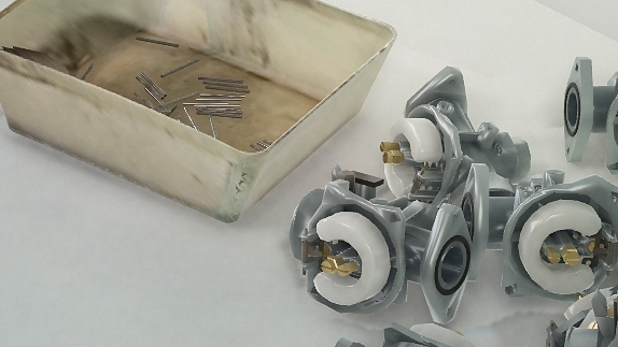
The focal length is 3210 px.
Q: how far away is the engine component located at (x=575, y=231) from the camera in this shot
Answer in centimeters.
A: 143 centimeters
Q: How far is the engine component located at (x=575, y=231) located from pixel (x=545, y=241), in centimeters?
A: 2 centimeters
Q: How far away does pixel (x=475, y=279) sit from the point where this was shot, in centimeters?
A: 144 centimeters
Q: What's the distance to pixel (x=417, y=187) from the camera position, in centimeters?
A: 146 centimeters
Q: Camera-to-pixel (x=129, y=52) range, in centimeters?
A: 159 centimeters
Q: Check whether the distance from the camera to pixel (x=617, y=163) is below 200 centimeters.
A: yep
Q: Pixel (x=496, y=158) is how far from the camera, in centimeters?
A: 148 centimeters
Q: What is the direct line distance between pixel (x=129, y=52) and pixel (x=444, y=73), in centimeters?
A: 18 centimeters
